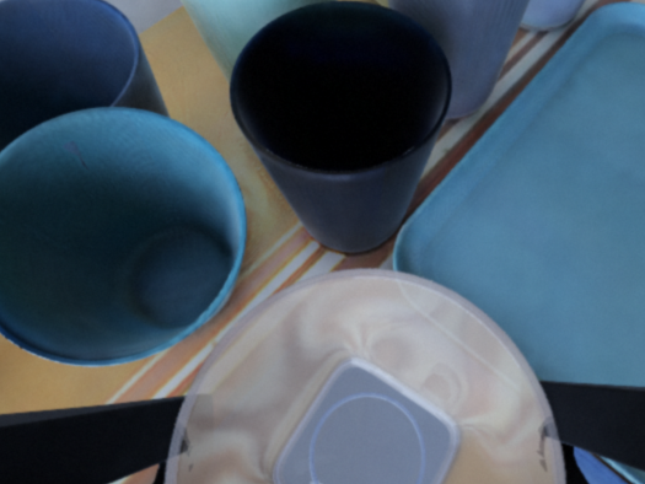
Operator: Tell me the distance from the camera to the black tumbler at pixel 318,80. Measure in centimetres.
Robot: 21.7 centimetres.
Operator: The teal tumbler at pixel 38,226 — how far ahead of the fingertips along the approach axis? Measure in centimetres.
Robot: 6.6 centimetres.
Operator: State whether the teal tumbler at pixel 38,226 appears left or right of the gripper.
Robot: Left.
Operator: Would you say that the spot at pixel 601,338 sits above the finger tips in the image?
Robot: Yes.
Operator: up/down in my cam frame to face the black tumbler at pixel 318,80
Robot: Up.
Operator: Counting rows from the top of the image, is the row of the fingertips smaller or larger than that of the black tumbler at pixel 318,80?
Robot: Larger.
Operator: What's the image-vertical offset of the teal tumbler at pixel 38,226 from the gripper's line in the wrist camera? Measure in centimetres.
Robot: Up: 3.6 centimetres.
